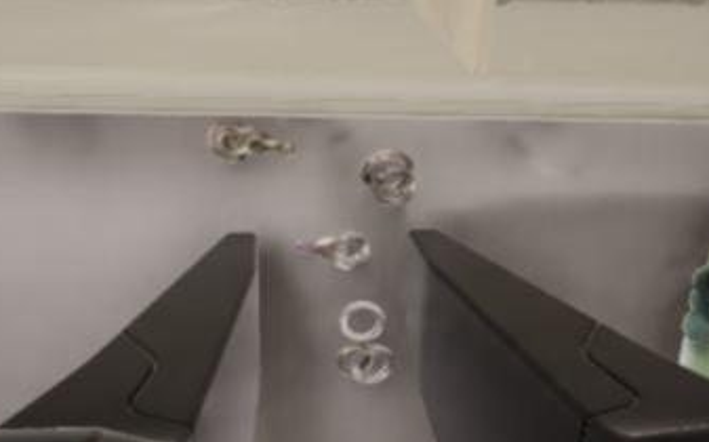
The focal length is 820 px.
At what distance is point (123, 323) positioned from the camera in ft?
0.402

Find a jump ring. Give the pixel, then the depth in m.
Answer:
(377, 192), 0.114 m

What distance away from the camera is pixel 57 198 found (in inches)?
4.43

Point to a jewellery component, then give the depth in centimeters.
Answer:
(329, 245), 11.7 centimeters

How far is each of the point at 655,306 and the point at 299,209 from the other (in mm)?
57

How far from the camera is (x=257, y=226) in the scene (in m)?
0.118

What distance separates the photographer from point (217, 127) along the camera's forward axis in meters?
0.108

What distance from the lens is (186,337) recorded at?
7.6cm

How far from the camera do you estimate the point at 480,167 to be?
0.117 m

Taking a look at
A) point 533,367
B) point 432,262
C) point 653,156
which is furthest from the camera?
point 653,156

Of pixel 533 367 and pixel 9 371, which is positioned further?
pixel 9 371

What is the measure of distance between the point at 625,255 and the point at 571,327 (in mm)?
49

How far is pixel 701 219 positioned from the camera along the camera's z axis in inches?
4.89

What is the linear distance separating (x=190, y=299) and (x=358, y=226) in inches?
1.54

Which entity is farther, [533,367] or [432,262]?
[432,262]

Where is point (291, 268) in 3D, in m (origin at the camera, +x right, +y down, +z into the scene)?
(-0.009, 0.007, 0.121)

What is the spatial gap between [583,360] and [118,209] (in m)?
0.068

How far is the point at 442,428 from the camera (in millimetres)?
98

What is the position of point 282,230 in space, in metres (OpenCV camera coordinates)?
(-0.010, 0.001, 0.118)
